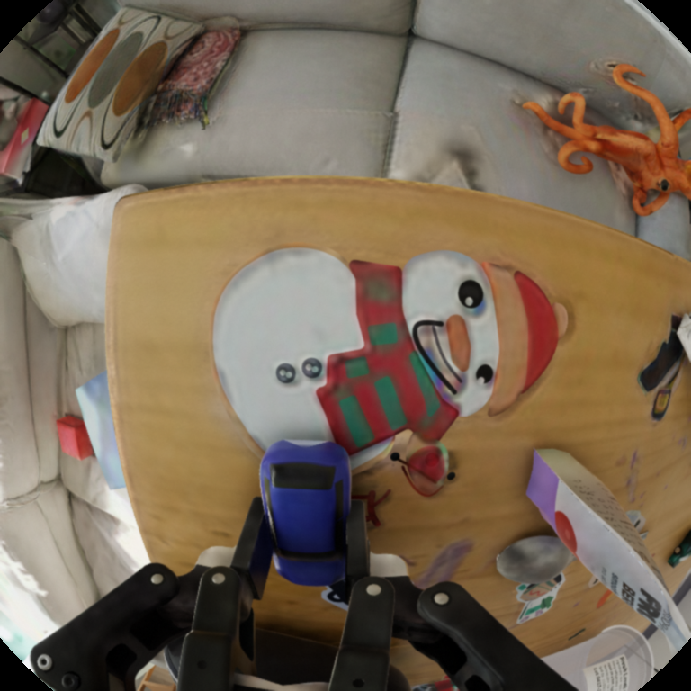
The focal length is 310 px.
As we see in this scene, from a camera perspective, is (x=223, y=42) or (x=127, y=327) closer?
(x=127, y=327)

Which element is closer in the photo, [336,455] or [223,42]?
[336,455]

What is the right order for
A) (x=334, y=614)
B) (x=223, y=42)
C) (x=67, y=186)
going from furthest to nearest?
(x=67, y=186) > (x=223, y=42) > (x=334, y=614)

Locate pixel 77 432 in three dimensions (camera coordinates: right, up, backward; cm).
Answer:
(-83.4, -27.1, -69.3)

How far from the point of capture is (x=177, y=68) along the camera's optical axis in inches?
20.70

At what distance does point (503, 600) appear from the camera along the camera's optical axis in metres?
0.134

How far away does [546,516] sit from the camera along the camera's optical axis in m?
0.107

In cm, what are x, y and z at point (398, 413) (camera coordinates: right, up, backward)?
(2.1, -2.7, -11.9)

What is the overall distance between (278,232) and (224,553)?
11.6 cm

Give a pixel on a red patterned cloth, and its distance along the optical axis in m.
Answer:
(205,66), 0.521 m

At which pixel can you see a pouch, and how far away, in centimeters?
[562,503], 9.1 centimeters

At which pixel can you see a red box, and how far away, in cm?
(68, 425), 68.5 cm

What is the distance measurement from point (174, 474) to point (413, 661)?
0.716 feet

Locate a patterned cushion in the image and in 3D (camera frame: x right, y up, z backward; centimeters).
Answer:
[82, 128], at (-64.7, 53.4, -43.4)

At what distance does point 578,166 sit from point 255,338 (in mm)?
899

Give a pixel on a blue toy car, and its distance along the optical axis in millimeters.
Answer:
[292,467], 95 millimeters

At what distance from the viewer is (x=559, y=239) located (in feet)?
0.363

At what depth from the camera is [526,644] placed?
0.144m

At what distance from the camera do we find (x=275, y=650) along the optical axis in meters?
0.109

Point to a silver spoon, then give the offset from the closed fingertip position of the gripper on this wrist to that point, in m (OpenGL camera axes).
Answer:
[524,561], offset (0.110, -0.047, -0.006)

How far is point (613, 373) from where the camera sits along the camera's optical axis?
0.117 m

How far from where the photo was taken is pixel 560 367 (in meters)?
0.117

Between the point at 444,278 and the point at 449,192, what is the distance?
0.036 m
